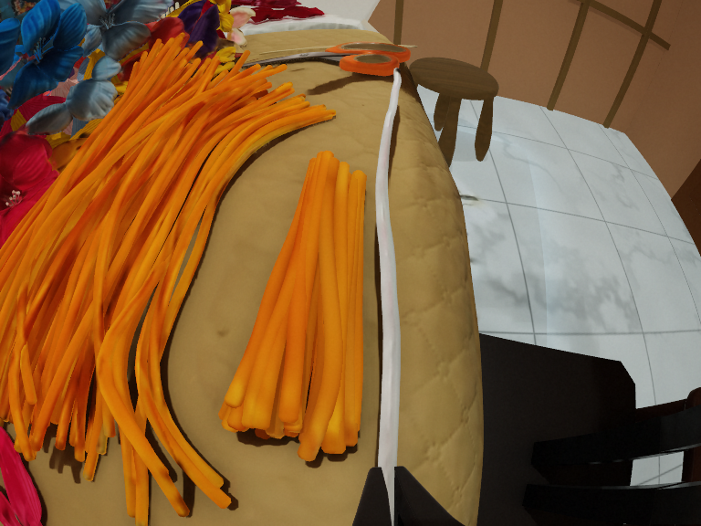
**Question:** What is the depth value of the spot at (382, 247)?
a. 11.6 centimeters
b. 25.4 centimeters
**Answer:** a.

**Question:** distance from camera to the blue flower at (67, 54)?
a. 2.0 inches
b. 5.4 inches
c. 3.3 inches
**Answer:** b.

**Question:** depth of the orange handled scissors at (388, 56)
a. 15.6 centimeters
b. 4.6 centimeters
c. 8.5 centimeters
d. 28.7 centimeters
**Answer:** d.

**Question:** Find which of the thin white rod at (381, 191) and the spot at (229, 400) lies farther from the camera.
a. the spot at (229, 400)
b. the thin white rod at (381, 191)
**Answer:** b.

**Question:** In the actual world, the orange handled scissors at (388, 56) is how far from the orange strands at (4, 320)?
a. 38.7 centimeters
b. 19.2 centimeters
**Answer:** a.

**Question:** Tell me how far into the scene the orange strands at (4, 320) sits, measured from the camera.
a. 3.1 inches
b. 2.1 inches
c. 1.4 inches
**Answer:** a.

